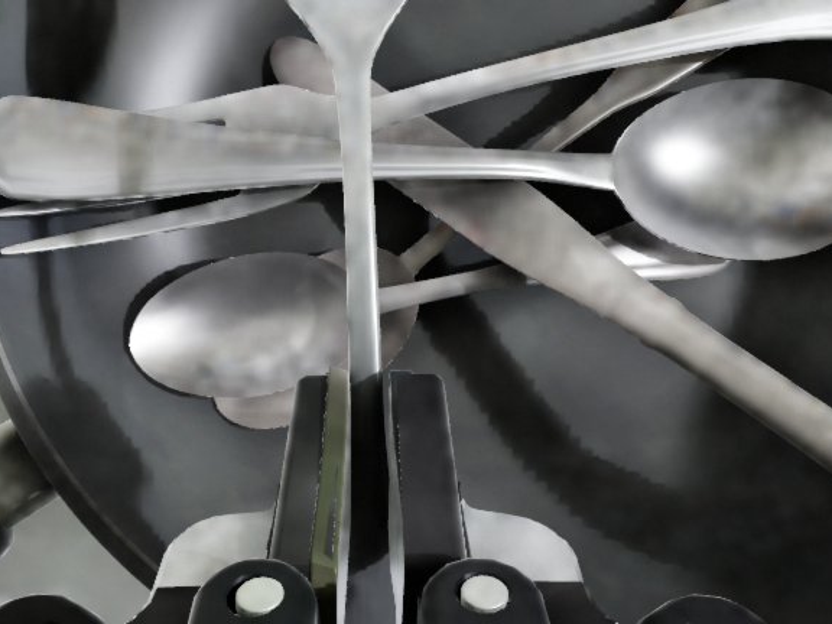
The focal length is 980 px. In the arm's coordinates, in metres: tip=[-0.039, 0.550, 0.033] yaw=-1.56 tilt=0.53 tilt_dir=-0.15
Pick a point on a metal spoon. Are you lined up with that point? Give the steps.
Metal spoon: pixel (780, 162)
Going straight down, the gripper lands at: (333, 403)
Error right in the picture: about 0.093 m
Error up in the picture: about 0.051 m
Picture right, in the arm's axes = (cos(yaw), sin(yaw)) = (cos(-1.56), sin(-1.56)) = (0.011, -1.000)
Picture up, in the arm's axes = (-sin(yaw), cos(yaw)) = (1.000, 0.011)
Move = error right * picture right + error up * picture up = 0.093 * (0.011, -1.000) + 0.051 * (1.000, 0.011) = (0.052, -0.092) m
Goal = tip + move = (-0.039, 0.550) + (0.052, -0.092) = (0.013, 0.458) m
Length of the move = sqrt(0.052^2 + (-0.092)^2) = 0.106 m
Lined up (within 0.02 m)? 0.106 >= 0.02, so no
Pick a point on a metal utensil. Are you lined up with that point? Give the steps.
Metal utensil: pixel (731, 18)
Going straight down, the gripper lands at: (333, 403)
Error right in the picture: about 0.071 m
Error up in the picture: about 0.072 m
Picture right, in the arm's axes = (cos(yaw), sin(yaw)) = (cos(-1.56), sin(-1.56)) = (0.011, -1.000)
Picture up, in the arm's axes = (-sin(yaw), cos(yaw)) = (1.000, 0.011)
Move = error right * picture right + error up * picture up = 0.071 * (0.011, -1.000) + 0.072 * (1.000, 0.011) = (0.073, -0.070) m
Goal = tip + move = (-0.039, 0.550) + (0.073, -0.070) = (0.034, 0.480) m
Length of the move = sqrt(0.073^2 + (-0.070)^2) = 0.101 m
Lined up (within 0.02 m)? 0.101 >= 0.02, so no
